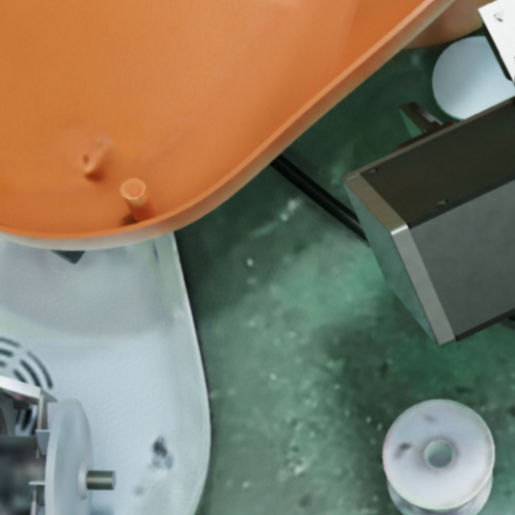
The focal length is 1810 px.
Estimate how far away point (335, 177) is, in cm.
76.0
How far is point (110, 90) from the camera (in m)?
0.70
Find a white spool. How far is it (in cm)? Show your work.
Pixel: (417, 453)
Edges: (383, 464), (493, 464)
Size in the image = 493 - 383 = 110 px
Physical size ≈ 4.0 cm
Distance from the camera = focal length · physical size / size in the image = 1810 · 4.0 / 110 = 65.8 cm
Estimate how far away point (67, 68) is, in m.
0.70
